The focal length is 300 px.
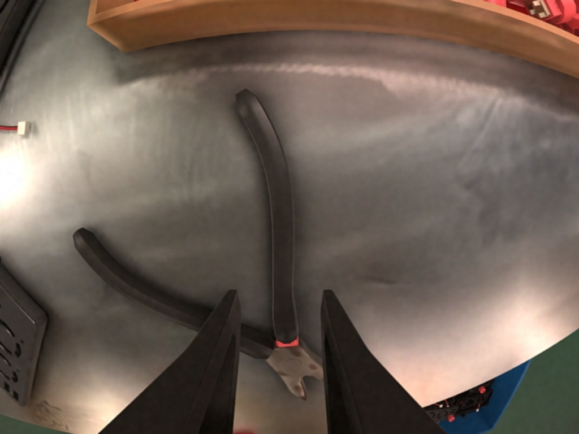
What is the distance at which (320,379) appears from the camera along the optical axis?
5.34 inches

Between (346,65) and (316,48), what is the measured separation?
0.56 inches

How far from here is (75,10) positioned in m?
0.101

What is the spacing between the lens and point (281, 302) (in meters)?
0.123

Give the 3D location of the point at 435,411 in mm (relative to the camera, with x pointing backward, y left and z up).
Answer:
(-635, -396, -529)

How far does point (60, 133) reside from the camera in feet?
0.380

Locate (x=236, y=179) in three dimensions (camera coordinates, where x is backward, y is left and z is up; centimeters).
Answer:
(-12.2, 2.2, 1.5)

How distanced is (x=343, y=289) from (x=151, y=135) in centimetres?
10.9

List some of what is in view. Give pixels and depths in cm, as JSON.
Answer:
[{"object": "crate housing", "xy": [473, 398], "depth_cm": 64.7}, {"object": "black handled cutting pliers", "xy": [282, 354], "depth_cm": 13.2}]

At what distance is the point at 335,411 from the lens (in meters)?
0.082

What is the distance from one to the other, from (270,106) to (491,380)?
0.982m

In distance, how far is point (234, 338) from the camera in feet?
0.309

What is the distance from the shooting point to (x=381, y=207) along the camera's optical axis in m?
0.124

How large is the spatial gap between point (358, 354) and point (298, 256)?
65 mm

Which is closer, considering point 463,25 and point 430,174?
point 463,25

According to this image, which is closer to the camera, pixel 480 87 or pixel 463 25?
pixel 463 25

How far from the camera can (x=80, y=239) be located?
0.118 meters
